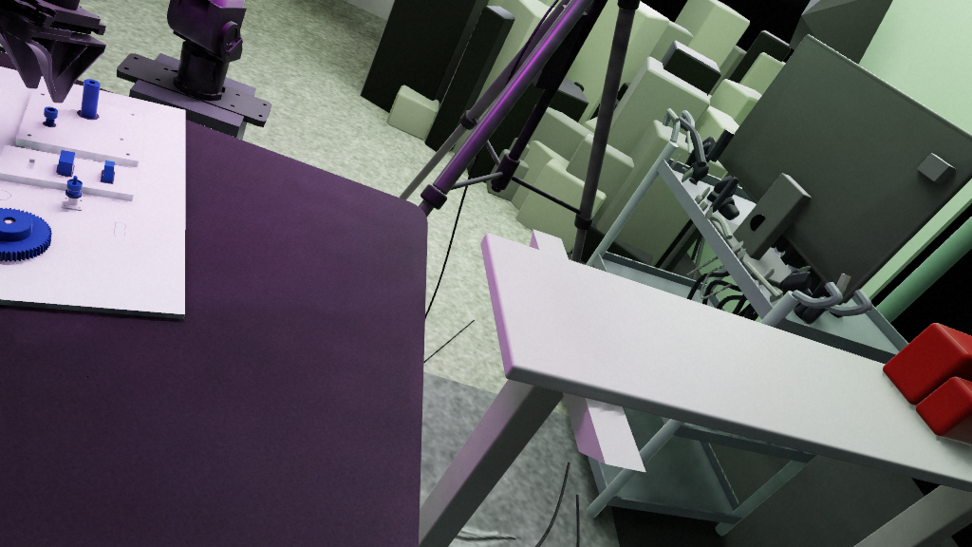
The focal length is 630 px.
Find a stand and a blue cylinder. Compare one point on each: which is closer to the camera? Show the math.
Stand: at (561, 25), depth ≈ 100.1 cm
Blue cylinder: at (88, 109), depth ≈ 71.6 cm
Compare the depths: 71.6 < 100.1
Closer: blue cylinder
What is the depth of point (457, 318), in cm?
202.5
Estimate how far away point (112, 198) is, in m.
0.65
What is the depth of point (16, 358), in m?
0.48
